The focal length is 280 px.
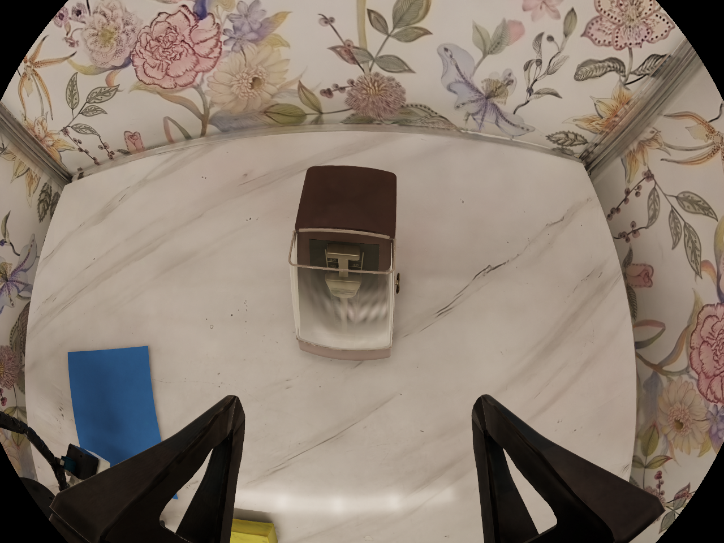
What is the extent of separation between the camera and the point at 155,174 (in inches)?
13.23

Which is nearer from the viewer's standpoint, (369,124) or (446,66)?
(446,66)

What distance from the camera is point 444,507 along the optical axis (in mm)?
217

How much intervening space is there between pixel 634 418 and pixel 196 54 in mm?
856

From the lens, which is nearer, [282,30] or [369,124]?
[282,30]

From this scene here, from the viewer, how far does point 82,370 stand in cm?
23.1

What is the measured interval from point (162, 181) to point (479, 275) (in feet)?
1.544

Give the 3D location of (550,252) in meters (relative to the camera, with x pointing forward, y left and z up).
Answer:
(0.320, -0.260, 0.026)

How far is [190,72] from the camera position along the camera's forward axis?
268 millimetres

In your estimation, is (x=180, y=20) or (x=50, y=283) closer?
(x=180, y=20)

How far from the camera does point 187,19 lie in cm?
19.0

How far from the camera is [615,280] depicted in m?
0.313

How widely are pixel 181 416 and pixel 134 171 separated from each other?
1.303 feet

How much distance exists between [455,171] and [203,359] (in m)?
0.396

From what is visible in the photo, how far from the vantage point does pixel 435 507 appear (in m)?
0.217

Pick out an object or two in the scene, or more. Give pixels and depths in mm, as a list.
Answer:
- brown metronome (348, 206): 95 mm

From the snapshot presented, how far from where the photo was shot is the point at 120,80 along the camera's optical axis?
0.232 meters

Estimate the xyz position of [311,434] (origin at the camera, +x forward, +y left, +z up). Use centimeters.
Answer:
(24.2, 5.1, -16.4)
